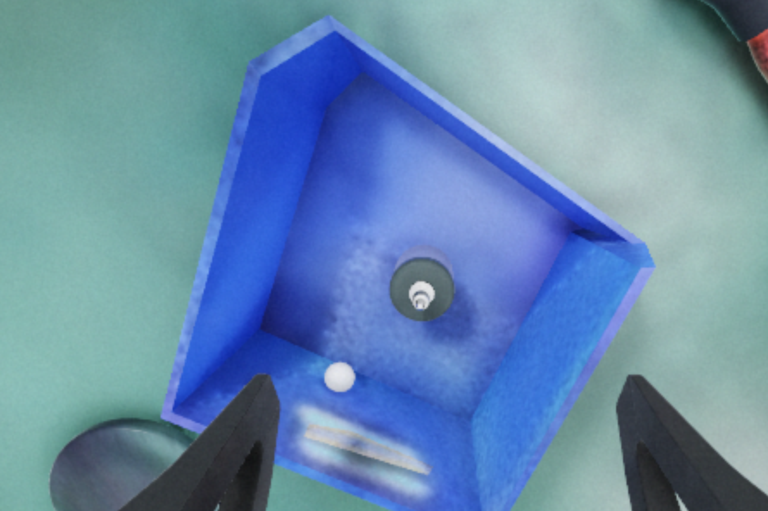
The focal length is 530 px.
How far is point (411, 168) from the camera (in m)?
0.18
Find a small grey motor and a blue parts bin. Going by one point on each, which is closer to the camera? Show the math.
Small grey motor: pixel (432, 275), depth ≈ 16.7 cm
Blue parts bin: pixel (287, 254), depth ≈ 18.9 cm
Comparison: 16.7 < 18.9
Closer: small grey motor
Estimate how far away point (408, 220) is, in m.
0.18
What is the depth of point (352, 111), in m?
0.17
